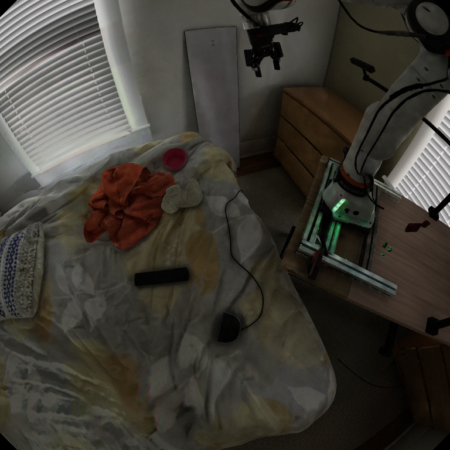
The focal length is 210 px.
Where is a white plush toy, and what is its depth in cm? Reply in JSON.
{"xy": [176, 199], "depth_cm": 80.4}
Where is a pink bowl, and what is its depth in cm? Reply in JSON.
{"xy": [170, 158], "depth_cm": 102.2}
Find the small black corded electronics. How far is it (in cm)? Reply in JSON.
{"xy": [231, 331], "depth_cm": 58.3}
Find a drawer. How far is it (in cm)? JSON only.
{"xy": [308, 129], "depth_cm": 134.8}
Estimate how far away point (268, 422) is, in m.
0.418
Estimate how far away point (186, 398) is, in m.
0.481
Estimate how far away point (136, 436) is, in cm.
39.0
